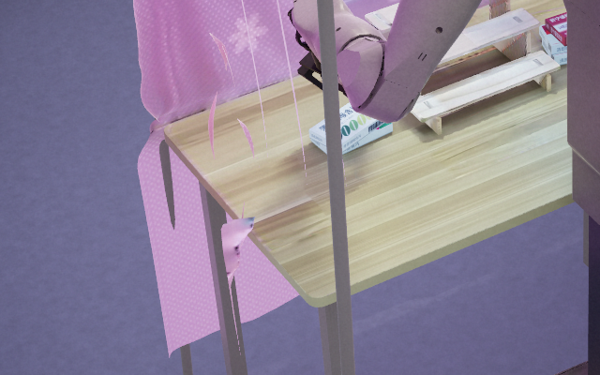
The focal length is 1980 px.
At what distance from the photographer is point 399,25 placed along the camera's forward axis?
2.94 meters

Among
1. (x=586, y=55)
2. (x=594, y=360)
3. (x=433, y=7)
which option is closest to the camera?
(x=433, y=7)

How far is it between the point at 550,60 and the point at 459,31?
827 mm

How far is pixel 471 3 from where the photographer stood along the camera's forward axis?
9.564ft

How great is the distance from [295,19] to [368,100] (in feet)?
1.26

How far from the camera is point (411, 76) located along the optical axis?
297.3cm

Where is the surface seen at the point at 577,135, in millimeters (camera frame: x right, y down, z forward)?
(463, -87, 3302)

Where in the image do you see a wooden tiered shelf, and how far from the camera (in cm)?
(508,26), 373.4 cm

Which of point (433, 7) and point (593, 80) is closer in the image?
point (433, 7)

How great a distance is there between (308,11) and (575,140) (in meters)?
0.50

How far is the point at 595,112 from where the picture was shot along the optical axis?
10.545 feet

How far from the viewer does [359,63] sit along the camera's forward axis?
3.01m

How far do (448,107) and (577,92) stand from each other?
43.5 centimetres

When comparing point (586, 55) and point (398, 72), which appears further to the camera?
point (586, 55)

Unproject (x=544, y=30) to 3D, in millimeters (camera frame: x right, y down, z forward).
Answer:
(471, -303, 3820)

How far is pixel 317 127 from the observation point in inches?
143.10

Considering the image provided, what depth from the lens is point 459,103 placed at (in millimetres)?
3653

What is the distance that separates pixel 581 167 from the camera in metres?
3.35
